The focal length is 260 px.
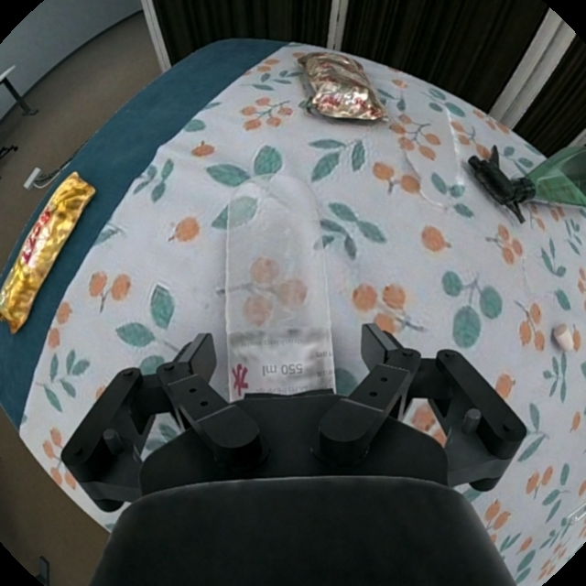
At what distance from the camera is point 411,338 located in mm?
187

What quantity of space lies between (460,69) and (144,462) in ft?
2.405

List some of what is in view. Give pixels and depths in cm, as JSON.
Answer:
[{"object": "beige cork", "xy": [563, 341], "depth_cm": 16.9}, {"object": "shiny snack packet", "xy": [340, 85], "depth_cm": 22.7}, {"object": "yellow snack packet", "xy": [18, 284], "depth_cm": 17.2}, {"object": "translucent bottle", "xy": [278, 276], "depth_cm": 13.1}]

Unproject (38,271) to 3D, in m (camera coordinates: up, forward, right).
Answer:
(0.023, 0.188, -0.269)

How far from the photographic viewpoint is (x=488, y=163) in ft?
0.682

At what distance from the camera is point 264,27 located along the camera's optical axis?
0.387m

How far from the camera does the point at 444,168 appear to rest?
9.23 inches

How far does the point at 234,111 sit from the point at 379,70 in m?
0.245

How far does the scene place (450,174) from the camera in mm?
233

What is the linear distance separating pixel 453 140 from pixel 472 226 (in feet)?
0.432

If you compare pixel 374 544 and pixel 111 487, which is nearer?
pixel 374 544

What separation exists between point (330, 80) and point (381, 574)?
1.136 feet

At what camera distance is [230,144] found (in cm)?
23.8

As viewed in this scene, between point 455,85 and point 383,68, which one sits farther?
point 455,85

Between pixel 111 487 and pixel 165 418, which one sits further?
pixel 165 418

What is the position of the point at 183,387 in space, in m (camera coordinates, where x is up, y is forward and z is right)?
(-0.031, 0.078, -0.036)

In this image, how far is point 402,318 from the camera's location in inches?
7.52

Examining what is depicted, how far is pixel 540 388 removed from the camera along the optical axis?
0.560 ft
